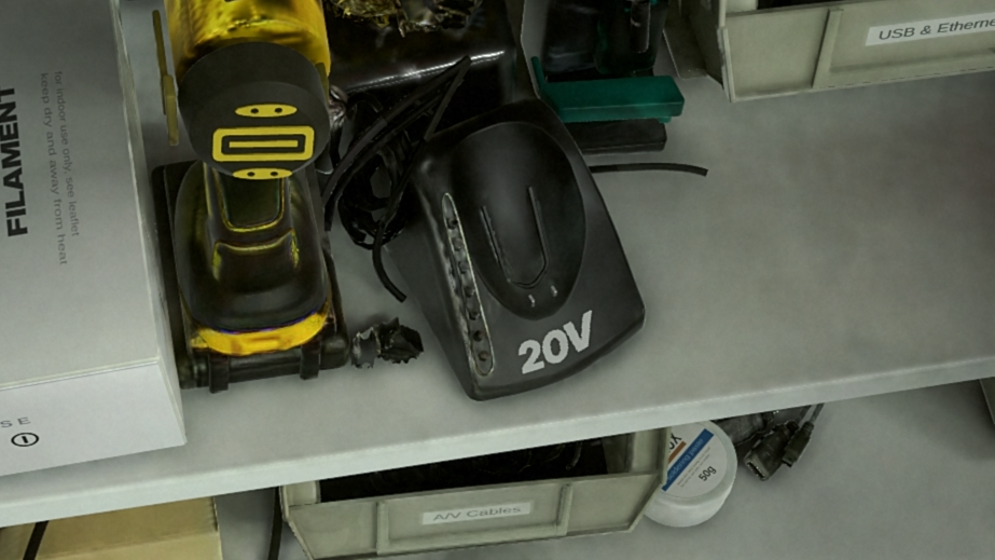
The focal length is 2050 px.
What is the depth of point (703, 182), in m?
0.938
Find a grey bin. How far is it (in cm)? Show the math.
Position in the image: (328, 521)
Opposite edges: (294, 533), (667, 476)
Apparent span = √((667 - 294)² + (533 - 476)²) = 377 px
Physical span ≈ 20.3 cm
Distance from the camera = focal length × physical span / apparent span = 2050 × 20.3 / 377 = 110.4 cm
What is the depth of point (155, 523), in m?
1.107
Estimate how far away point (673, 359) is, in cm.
87.8
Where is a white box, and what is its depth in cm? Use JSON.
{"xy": [17, 315], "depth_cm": 79.7}
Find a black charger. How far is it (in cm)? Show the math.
Position in the image: (475, 200)
Opposite edges: (446, 128), (570, 376)
Apparent span = √((570 - 446)² + (376 - 128)²) = 277 px
Physical span ≈ 11.7 cm
Distance from the camera = focal length × physical span / apparent span = 2050 × 11.7 / 277 = 86.6 cm
